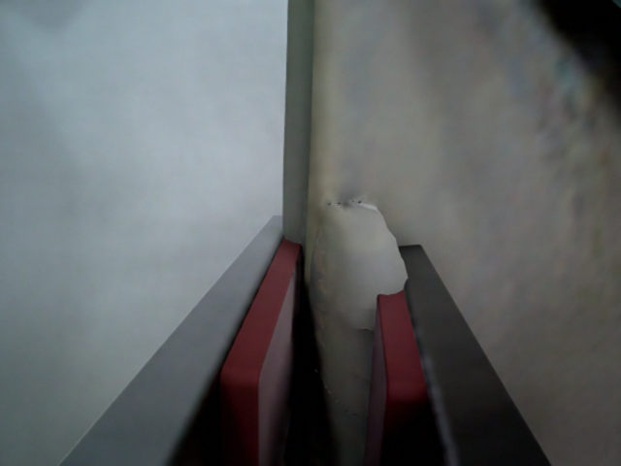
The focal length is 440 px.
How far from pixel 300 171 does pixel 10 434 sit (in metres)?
0.25

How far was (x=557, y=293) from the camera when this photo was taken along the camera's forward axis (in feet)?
0.24

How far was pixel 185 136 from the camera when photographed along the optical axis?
249 millimetres

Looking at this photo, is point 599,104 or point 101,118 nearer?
point 599,104

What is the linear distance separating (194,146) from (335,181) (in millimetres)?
213

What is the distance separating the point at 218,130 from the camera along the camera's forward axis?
0.26 m

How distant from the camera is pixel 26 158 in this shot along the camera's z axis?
21.8 cm

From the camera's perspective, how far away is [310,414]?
6.4 cm

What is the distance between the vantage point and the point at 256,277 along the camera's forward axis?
0.05m

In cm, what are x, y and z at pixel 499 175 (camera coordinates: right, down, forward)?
(2.7, -0.8, 6.3)

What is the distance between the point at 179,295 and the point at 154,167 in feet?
0.24

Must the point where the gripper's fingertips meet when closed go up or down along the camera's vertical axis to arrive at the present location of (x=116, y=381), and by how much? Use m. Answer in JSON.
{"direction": "down", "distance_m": 0.073}

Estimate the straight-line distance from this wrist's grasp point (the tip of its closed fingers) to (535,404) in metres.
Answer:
0.04

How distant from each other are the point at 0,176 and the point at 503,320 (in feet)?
0.77

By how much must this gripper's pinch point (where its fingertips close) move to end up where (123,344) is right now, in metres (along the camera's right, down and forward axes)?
(-0.109, 0.053, 0.171)

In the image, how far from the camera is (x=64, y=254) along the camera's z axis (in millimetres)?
230

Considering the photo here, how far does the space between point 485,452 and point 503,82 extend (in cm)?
4.9

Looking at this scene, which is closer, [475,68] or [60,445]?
[475,68]

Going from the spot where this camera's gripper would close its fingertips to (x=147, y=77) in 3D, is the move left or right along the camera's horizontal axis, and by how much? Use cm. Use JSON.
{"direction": "left", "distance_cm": 9.2}

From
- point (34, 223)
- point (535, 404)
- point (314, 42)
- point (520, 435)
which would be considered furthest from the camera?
point (34, 223)

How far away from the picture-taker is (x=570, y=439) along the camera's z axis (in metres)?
0.09

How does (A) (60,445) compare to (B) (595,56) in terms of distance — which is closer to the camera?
(B) (595,56)

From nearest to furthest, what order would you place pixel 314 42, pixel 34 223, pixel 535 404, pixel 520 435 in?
1. pixel 520 435
2. pixel 314 42
3. pixel 535 404
4. pixel 34 223

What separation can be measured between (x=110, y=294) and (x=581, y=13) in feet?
0.79

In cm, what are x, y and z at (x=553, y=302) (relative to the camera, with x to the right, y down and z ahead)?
(4.1, 1.2, 7.4)

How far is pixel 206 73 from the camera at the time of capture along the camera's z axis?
0.821 feet

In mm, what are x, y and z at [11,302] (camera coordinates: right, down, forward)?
(-150, 35, 222)
